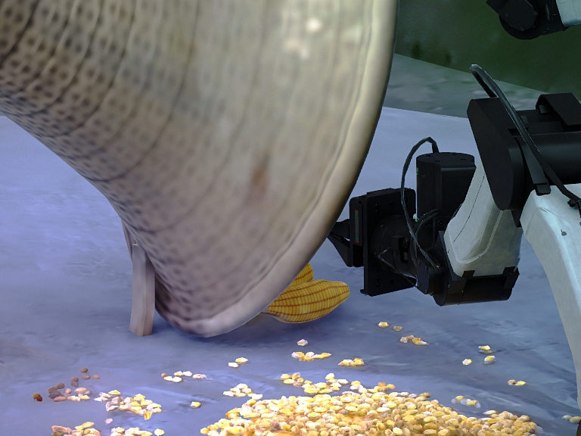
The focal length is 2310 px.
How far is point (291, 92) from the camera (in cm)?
231.7
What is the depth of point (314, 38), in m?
2.325
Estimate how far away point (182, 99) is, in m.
2.280
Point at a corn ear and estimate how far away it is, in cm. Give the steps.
Position in the image: (290, 308)
Edges: (300, 283), (309, 320)
Span in pixels = √((309 − 300)² + (320 − 283)²) = 38 px
Real span ≈ 4.3 cm
Distance = focal length × real span / span in pixels = 2310 × 4.3 / 38 = 261.4 cm
